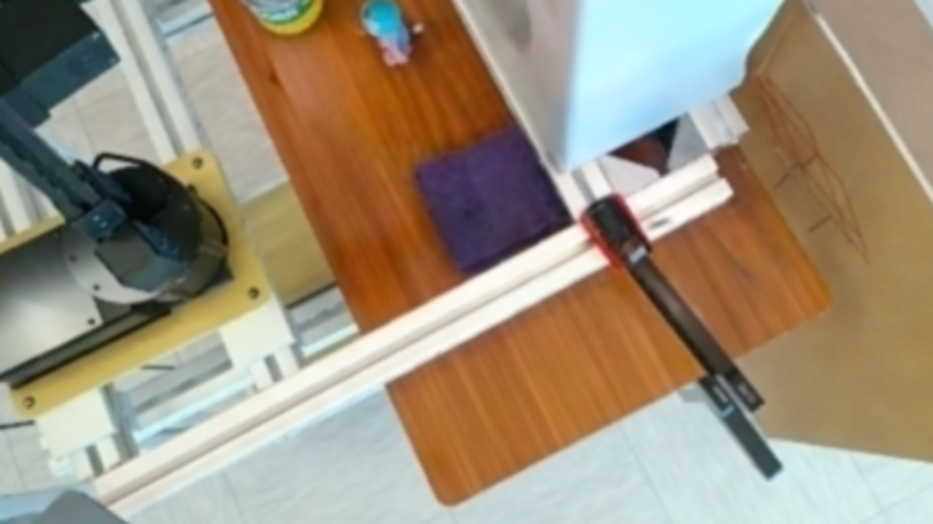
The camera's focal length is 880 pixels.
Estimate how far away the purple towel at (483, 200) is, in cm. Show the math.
Actual span ≈ 10.3 cm
Edge pixels: (436, 224), (543, 171)
Apparent span = √((543 - 436)² + (224 - 171)²) = 119 px
Distance = focal length × actual span / apparent span = 880 × 10.3 / 119 = 76.2 cm
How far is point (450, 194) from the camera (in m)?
0.757
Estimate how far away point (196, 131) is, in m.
0.757
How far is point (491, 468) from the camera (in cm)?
72.0
